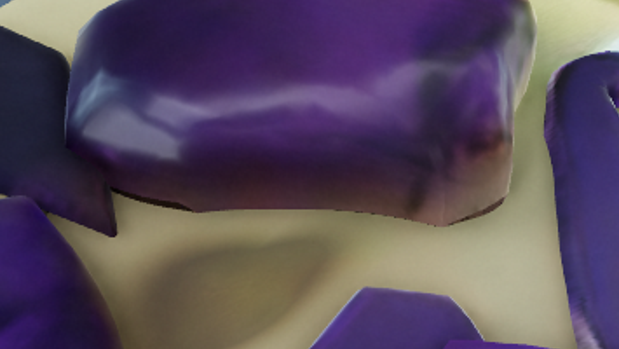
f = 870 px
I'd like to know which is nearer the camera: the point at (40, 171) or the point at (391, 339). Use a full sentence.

The nearer to the camera, of the point at (40, 171) and the point at (391, 339), is the point at (391, 339).

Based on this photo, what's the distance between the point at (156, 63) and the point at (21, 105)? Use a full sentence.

Measured in 3D, the distance from the point at (156, 63) to the point at (21, 105) is 77 millimeters.

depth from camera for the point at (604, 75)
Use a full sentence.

From the lens, the point at (604, 75) is about 451 millimeters away.

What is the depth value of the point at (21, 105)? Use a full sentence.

The distance from the camera to the point at (21, 105) is 427 millimeters.

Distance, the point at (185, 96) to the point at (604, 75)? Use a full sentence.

A string stretched from the point at (185, 96) to the point at (604, 75) would measure 221 millimeters.

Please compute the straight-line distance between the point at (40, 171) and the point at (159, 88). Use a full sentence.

From the point at (40, 171) to the point at (159, 88) it is 66 millimeters.

